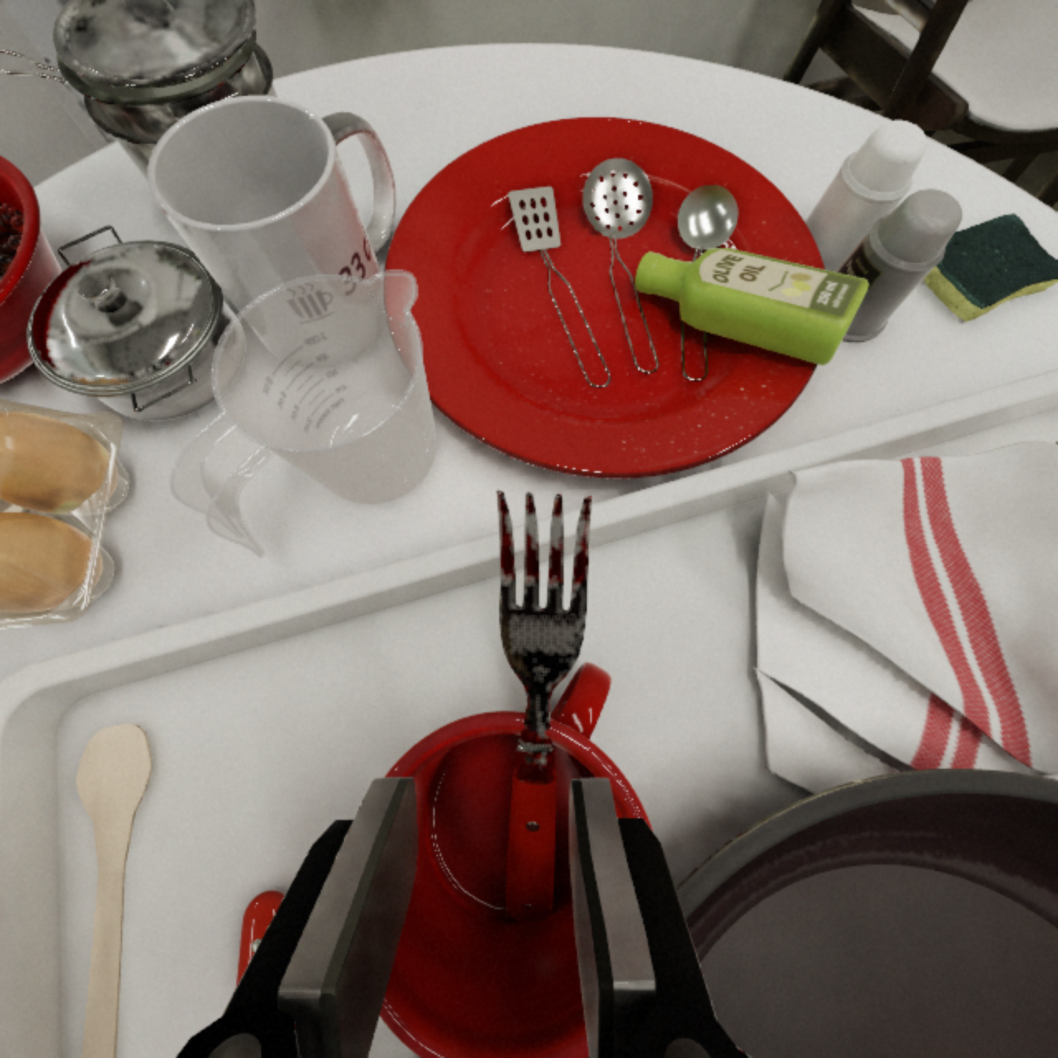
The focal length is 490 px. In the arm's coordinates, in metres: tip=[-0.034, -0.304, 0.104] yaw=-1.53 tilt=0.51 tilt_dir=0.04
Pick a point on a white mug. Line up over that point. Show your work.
White mug: pixel (243, 174)
Where the gripper would land: (514, 739)
Gap right in the image: about -0.142 m
Gap up in the image: about 0.273 m
Image right, in the arm's axes = (cos(yaw), sin(yaw)) = (cos(-1.53), sin(-1.53)) = (0.041, -0.999)
Image up, in the arm's axes = (-sin(yaw), cos(yaw)) = (0.999, 0.041)
Move = gap right * image right + gap up * image up = -0.142 * (0.041, -0.999) + 0.273 * (0.999, 0.041) = (0.267, 0.153) m
Target = tip + move = (-0.034, -0.304) + (0.267, 0.153) = (0.233, -0.151) m
Distance to move = sqrt(0.267^2 + 0.153^2) = 0.308 m
Already lined up (within 0.02 m)? 0.308 >= 0.02, so no
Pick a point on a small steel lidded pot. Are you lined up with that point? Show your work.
Small steel lidded pot: pixel (142, 402)
Where the gripper would land: (514, 739)
Gap right in the image: about -0.200 m
Gap up in the image: about 0.166 m
Image right, in the arm's axes = (cos(yaw), sin(yaw)) = (cos(-1.53), sin(-1.53)) = (0.041, -0.999)
Image up, in the arm's axes = (-sin(yaw), cos(yaw)) = (0.999, 0.041)
Move = gap right * image right + gap up * image up = -0.200 * (0.041, -0.999) + 0.166 * (0.999, 0.041) = (0.158, 0.207) m
Target = tip + move = (-0.034, -0.304) + (0.158, 0.207) = (0.124, -0.097) m
Distance to move = sqrt(0.158^2 + 0.207^2) = 0.260 m
Lined up (within 0.02 m)? 0.260 >= 0.02, so no
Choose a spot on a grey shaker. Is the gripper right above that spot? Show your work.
Grey shaker: pixel (898, 233)
Where the gripper would land: (514, 739)
Gap right in the image: about 0.189 m
Gap up in the image: about 0.238 m
Image right, in the arm's axes = (cos(yaw), sin(yaw)) = (cos(-1.53), sin(-1.53)) = (0.041, -0.999)
Image up, in the arm's axes = (-sin(yaw), cos(yaw)) = (0.999, 0.041)
Move = gap right * image right + gap up * image up = 0.189 * (0.041, -0.999) + 0.238 * (0.999, 0.041) = (0.246, -0.179) m
Target = tip + move = (-0.034, -0.304) + (0.246, -0.179) = (0.212, -0.483) m
Distance to move = sqrt(0.246^2 + (-0.179)^2) = 0.304 m
Lined up (within 0.02 m)? 0.304 >= 0.02, so no
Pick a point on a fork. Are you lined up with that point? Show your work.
Fork: pixel (541, 632)
Where the gripper would land: (514, 739)
Gap right in the image: about 0.010 m
Gap up in the image: about 0.038 m
Image right, in the arm's axes = (cos(yaw), sin(yaw)) = (cos(-1.53), sin(-1.53)) = (0.041, -0.999)
Image up, in the arm's axes = (-sin(yaw), cos(yaw)) = (0.999, 0.041)
Move = gap right * image right + gap up * image up = 0.010 * (0.041, -0.999) + 0.038 * (0.999, 0.041) = (0.038, -0.008) m
Target = tip + move = (-0.034, -0.304) + (0.038, -0.008) = (0.004, -0.312) m
Distance to move = sqrt(0.038^2 + (-0.008)^2) = 0.039 m
Lined up (within 0.02 m)? 0.039 >= 0.02, so no
